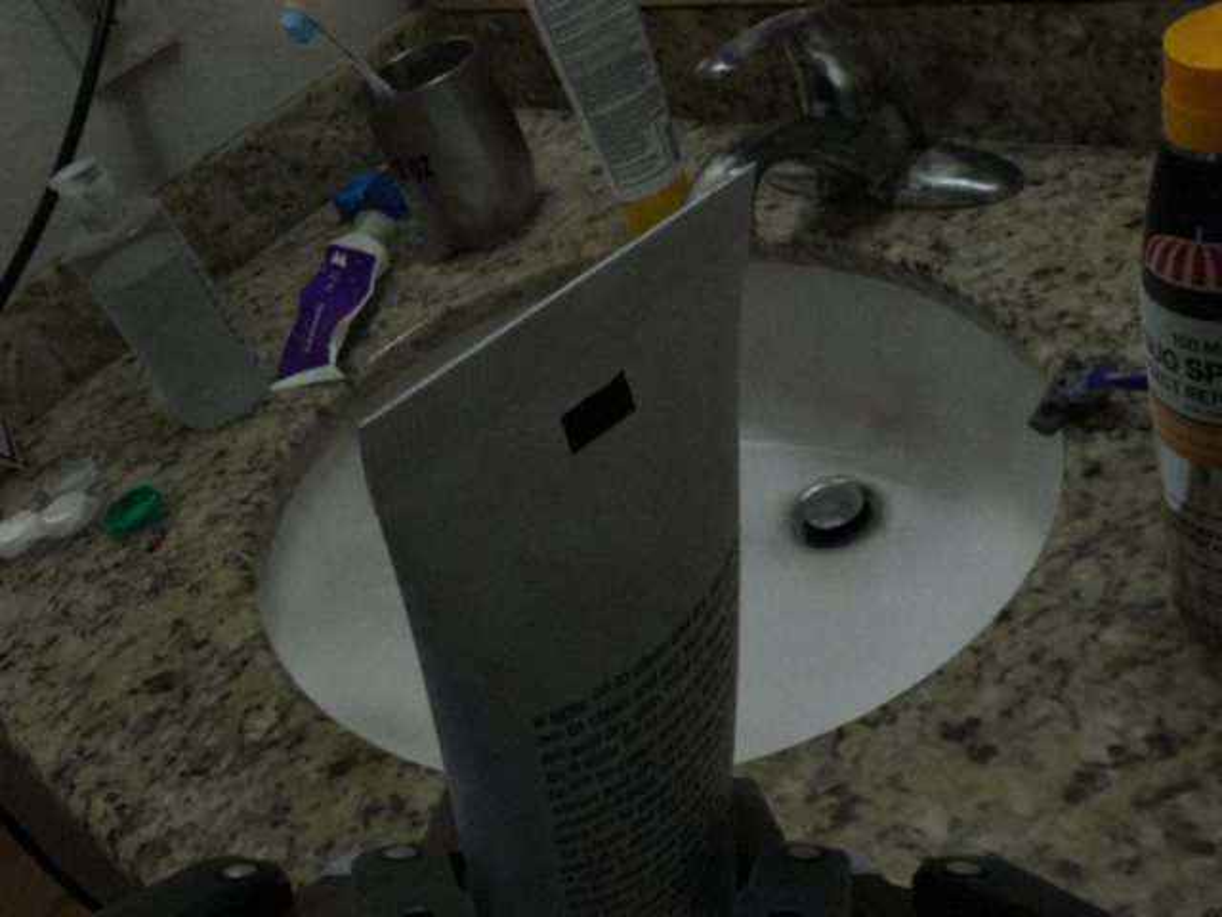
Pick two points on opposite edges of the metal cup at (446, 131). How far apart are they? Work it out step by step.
Real size ≈ 13.0 cm
Opposite edges: (406, 51), (498, 234)
Size in pixels = √((498 − 406)² + (234 − 51)²) = 205 px
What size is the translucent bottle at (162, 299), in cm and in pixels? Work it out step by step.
Real size ≈ 12.7 cm
Opposite edges: (112, 228), (244, 413)
Size in pixels = √((244 − 112)² + (413 − 228)²) = 227 px
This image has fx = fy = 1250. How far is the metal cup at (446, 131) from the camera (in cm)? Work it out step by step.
Distance from the camera = focal length × real size ÷ size in pixels = 1250 × 13.0 ÷ 205 = 79.3 cm
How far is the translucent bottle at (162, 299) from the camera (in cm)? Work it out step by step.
Distance from the camera = focal length × real size ÷ size in pixels = 1250 × 12.7 ÷ 227 = 69.9 cm
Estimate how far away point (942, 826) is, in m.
0.382
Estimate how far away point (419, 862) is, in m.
0.152
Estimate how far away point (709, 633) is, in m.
0.151
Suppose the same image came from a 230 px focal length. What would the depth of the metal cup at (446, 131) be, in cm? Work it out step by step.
Distance from the camera = focal length × real size ÷ size in pixels = 230 × 13.0 ÷ 205 = 14.6 cm
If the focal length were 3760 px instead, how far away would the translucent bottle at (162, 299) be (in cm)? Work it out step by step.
Distance from the camera = focal length × real size ÷ size in pixels = 3760 × 12.7 ÷ 227 = 210.4 cm
